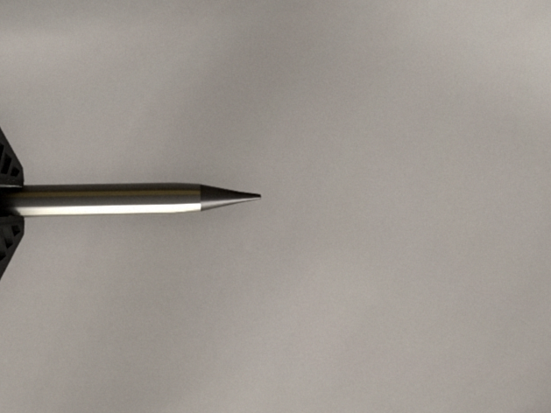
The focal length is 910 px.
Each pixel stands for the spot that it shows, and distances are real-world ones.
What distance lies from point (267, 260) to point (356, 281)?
26mm

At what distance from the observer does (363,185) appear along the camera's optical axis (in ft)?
0.852

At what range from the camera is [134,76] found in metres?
0.259

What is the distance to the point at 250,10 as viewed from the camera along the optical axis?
0.261m

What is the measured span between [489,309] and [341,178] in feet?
0.190

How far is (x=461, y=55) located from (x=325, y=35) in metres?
0.040

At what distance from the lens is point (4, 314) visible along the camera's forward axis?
0.255 m

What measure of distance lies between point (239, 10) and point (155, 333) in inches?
3.74

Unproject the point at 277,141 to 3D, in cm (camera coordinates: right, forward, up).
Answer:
(0.1, 25.8, 1.8)

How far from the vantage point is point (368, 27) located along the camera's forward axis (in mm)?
261

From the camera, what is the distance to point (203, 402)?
253 mm

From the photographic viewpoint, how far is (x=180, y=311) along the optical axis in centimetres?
25.5

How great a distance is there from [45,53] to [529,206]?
145mm

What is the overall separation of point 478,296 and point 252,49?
0.316 feet

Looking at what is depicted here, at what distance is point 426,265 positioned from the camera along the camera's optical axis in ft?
0.861

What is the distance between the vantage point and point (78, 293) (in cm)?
25.7

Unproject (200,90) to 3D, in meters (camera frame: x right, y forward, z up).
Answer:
(-0.021, 0.260, 0.033)

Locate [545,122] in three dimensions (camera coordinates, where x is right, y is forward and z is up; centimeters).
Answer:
(7.9, 26.7, 2.5)
